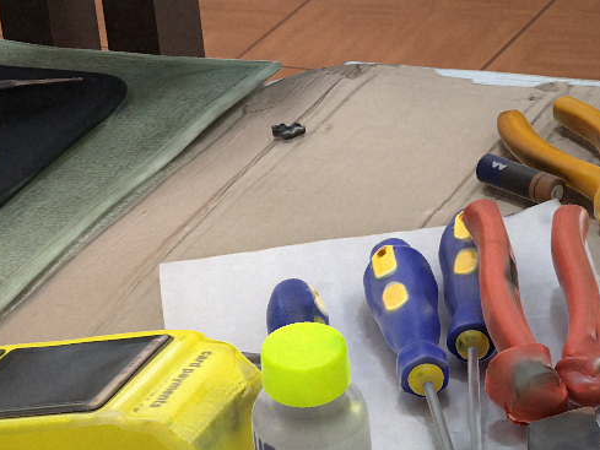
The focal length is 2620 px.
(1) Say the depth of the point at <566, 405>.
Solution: roughly 1.11m
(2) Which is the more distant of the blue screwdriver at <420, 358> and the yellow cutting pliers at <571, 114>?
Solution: the yellow cutting pliers
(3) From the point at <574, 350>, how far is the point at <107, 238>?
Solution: roughly 0.33m
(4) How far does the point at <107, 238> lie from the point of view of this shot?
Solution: roughly 1.37m
